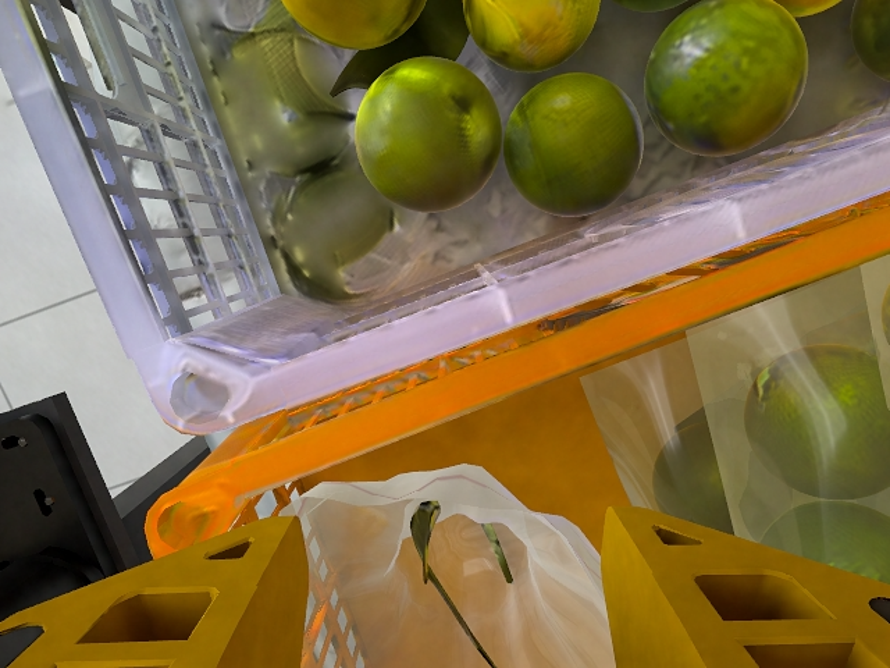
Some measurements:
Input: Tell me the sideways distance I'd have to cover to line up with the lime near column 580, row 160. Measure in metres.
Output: Right: 0.053m.
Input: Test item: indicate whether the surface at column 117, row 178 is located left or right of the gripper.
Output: Left.
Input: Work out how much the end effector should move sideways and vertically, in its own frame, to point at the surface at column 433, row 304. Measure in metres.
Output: Left: 0.004m; down: 0.035m.
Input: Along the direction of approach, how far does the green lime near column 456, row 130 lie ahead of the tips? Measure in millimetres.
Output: 175mm.
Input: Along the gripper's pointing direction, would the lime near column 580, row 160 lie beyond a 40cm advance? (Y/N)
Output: N.
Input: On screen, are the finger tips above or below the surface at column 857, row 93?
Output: Below.
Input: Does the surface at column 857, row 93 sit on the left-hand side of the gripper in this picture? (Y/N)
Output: N.
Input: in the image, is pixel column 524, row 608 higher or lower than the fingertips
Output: Lower.
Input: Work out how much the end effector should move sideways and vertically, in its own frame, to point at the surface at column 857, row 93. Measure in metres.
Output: Right: 0.192m; up: 0.026m.
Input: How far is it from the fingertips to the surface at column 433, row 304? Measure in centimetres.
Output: 14.9cm.
